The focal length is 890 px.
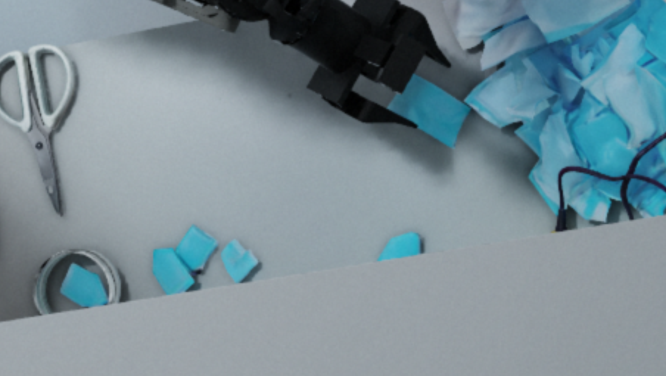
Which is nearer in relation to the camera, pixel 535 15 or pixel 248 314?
pixel 248 314

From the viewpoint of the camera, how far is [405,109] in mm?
886

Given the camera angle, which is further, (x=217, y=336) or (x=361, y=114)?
(x=361, y=114)

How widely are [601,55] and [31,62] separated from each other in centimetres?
56.8

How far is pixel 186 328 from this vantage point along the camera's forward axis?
537 mm

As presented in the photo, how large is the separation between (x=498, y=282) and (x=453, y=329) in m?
0.04

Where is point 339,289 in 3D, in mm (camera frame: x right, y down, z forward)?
(4, 60, 529)

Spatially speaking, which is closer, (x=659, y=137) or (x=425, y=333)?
(x=425, y=333)

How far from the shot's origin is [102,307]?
1.783 ft

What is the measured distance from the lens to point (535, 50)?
852 millimetres

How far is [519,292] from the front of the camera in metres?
0.52

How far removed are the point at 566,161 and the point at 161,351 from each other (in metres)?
0.46

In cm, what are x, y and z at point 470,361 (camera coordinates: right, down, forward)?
(7.9, 10.0, 51.9)

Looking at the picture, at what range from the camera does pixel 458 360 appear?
0.52 meters

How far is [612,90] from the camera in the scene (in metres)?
0.78

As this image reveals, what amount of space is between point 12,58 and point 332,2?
38.1cm

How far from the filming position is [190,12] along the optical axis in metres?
0.71

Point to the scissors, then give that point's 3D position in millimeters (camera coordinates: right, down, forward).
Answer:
(41, 133), at (-301, -56, 919)
